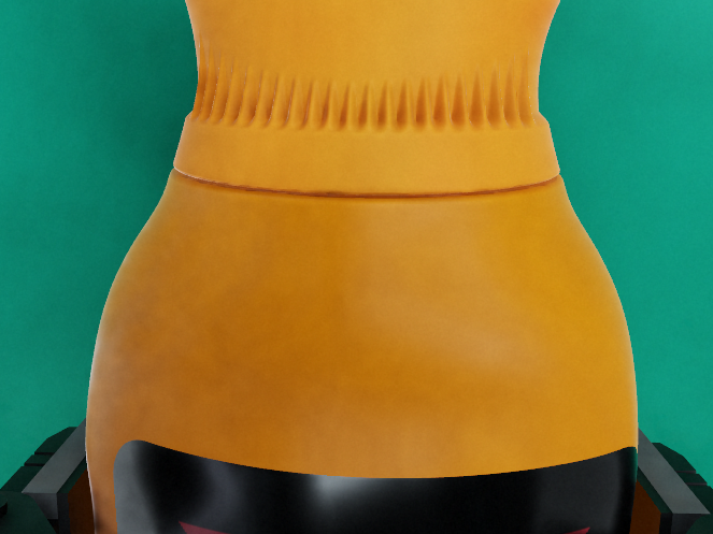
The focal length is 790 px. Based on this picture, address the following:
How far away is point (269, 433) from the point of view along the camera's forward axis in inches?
3.64

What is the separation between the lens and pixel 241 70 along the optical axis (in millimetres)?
96

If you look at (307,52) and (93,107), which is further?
(93,107)

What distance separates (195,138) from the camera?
0.333 feet

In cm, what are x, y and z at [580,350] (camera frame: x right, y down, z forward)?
(2.7, 1.0, 9.6)

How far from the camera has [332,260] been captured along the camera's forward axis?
89 mm

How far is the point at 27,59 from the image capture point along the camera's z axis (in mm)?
194

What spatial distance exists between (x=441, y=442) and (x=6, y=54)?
15.9 cm

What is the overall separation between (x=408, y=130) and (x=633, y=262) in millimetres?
113

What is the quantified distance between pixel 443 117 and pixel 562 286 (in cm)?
2.5

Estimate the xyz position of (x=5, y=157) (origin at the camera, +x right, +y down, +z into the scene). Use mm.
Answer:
(-90, -28, 200)

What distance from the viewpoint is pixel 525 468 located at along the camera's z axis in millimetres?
95

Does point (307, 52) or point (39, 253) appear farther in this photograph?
point (39, 253)

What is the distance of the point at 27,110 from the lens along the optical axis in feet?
0.646

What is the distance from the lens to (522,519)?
0.316ft

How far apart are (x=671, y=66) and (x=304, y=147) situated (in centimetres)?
11.8

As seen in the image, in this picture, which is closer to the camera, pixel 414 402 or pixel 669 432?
pixel 414 402

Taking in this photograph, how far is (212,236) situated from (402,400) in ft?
0.098

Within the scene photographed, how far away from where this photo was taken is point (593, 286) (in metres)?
0.101

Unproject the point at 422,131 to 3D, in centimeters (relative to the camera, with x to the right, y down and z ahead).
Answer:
(0.7, -1.5, 9.1)

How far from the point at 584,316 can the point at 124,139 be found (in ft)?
0.445
